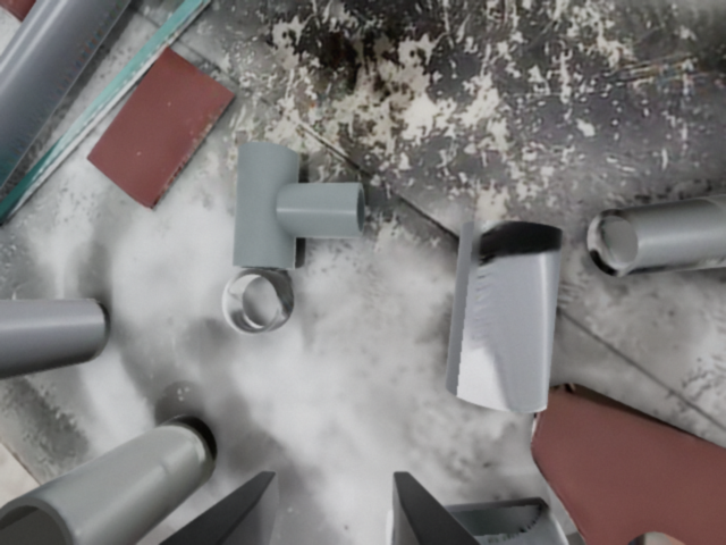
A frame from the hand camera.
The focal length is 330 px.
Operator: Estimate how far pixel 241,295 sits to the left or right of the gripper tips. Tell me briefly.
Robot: Looks like 0.049 m left.
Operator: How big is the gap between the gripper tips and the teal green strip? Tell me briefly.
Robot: 0.224 m from the fingertips.
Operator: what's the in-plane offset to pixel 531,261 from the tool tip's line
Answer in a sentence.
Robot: Shift 0.058 m right and 0.055 m up.
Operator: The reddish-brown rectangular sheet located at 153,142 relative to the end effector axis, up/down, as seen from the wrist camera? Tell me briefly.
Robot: 0.105 m up in the tool frame.
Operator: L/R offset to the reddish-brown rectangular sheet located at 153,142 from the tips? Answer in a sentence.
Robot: It comes to 0.096 m left.
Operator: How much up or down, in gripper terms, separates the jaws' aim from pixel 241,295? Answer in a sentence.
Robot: Go 0.033 m up.
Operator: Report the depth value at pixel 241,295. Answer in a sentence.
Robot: That's 0.150 m.
